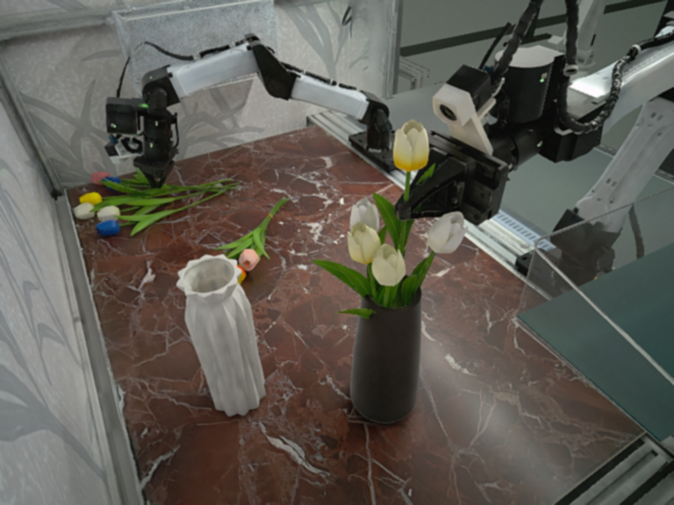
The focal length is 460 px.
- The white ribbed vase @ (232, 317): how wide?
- 78 millimeters.
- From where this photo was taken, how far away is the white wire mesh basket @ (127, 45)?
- 1009 millimeters.
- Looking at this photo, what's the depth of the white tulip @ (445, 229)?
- 452 millimeters.
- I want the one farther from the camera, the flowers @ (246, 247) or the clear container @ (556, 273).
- The flowers.
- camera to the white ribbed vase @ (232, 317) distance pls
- 547 millimeters.
